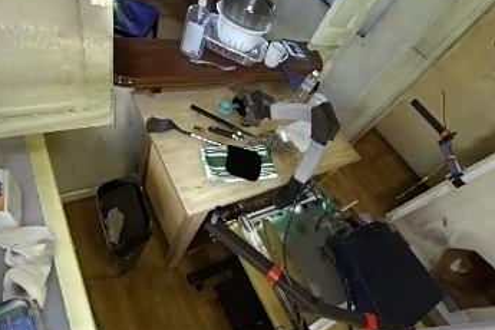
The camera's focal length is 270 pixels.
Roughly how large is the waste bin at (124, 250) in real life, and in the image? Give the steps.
Actual size ≈ 46.0 cm
Opposite edges: (112, 179), (138, 259)
Apparent size = √((138 − 112)² + (259 − 179)²) = 84 px
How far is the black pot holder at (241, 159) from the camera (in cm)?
114.6
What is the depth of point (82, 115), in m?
0.614
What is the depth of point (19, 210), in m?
0.800
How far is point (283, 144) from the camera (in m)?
1.309
